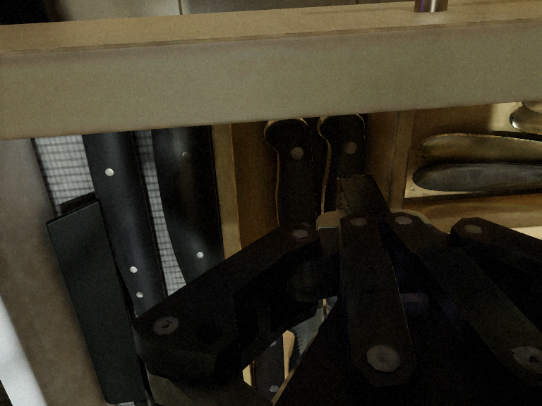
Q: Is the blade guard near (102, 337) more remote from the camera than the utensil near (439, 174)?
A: Yes
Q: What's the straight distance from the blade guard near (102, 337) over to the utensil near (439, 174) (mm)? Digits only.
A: 199
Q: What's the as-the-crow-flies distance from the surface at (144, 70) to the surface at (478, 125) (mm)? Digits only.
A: 163
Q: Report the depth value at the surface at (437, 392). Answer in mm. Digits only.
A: 74
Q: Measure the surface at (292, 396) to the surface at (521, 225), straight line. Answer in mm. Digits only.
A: 156
